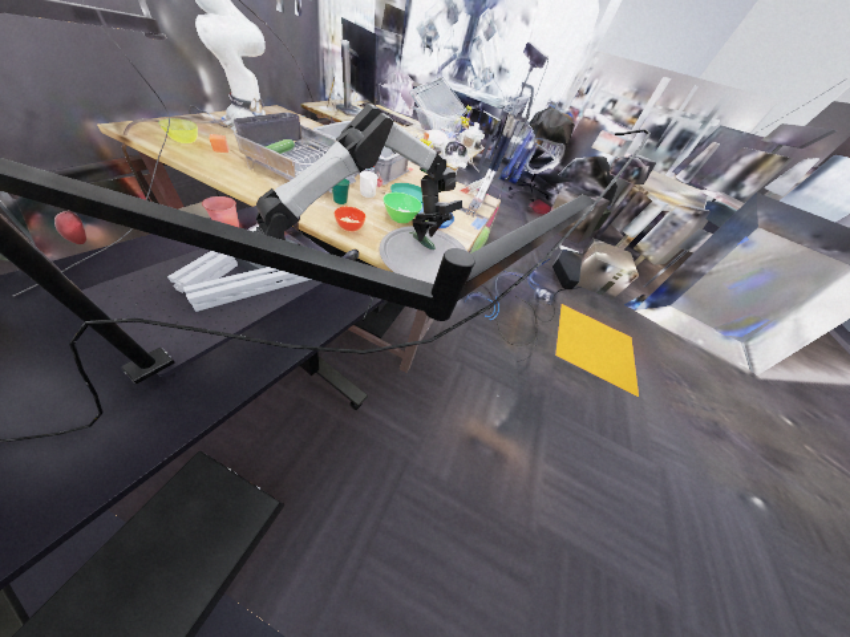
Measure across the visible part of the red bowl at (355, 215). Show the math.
Real size ≈ 11.6 cm
Edge pixels: (334, 211), (363, 225)
Size in the image = √((363 − 334)² + (225 − 211)²) = 32 px
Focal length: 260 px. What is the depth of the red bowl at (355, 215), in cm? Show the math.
Depth = focal length × real size / size in the image = 260 × 11.6 / 32 = 94.2 cm
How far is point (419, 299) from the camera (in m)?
0.223
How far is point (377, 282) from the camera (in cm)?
21.8
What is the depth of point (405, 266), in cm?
88.8
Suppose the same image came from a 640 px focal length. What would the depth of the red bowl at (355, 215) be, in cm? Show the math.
Depth = focal length × real size / size in the image = 640 × 11.6 / 32 = 232.0 cm
